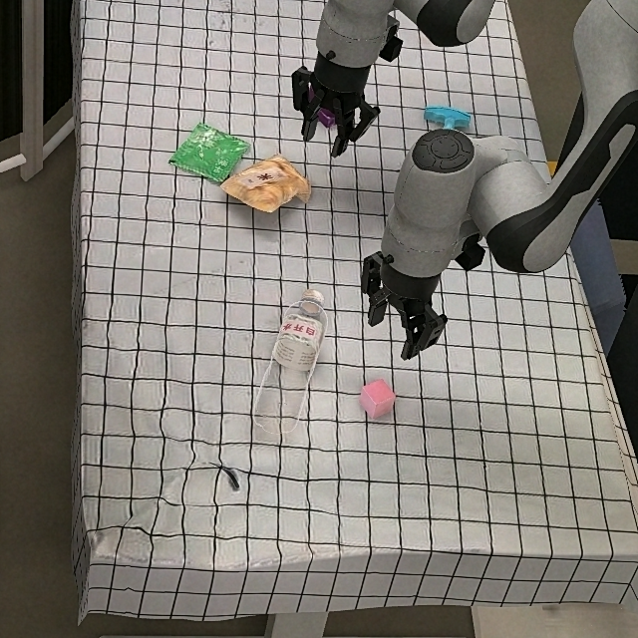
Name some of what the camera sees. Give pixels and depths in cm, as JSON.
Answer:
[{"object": "pink cube", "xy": [371, 398], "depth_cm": 214.6}, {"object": "green packet", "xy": [210, 159], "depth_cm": 242.7}, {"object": "clear plastic water bottle", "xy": [302, 318], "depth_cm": 218.5}, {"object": "tan snack bag", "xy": [256, 180], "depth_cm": 236.8}]

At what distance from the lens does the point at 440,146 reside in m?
1.90

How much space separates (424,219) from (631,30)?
31.8 cm

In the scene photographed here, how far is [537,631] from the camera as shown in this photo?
2694 mm

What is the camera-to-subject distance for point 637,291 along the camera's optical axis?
7.984 ft

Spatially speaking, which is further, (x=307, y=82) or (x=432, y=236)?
(x=307, y=82)

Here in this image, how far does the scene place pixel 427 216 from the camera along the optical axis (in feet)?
6.31

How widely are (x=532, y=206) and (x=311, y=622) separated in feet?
2.88

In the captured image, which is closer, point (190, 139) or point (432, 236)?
point (432, 236)

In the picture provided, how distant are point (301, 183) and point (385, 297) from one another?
1.193 feet

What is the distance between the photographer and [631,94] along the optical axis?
1838 mm

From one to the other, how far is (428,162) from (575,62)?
20.1cm

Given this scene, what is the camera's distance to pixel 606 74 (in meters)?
1.84

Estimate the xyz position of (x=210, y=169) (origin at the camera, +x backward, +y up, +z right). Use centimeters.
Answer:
(-241.5, 21.8, -15.8)

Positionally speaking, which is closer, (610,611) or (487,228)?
(487,228)

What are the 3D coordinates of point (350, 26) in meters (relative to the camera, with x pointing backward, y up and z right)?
(-2.171, 0.384, 0.041)

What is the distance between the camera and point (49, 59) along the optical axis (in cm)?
311.2

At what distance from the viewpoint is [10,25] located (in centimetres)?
294.5
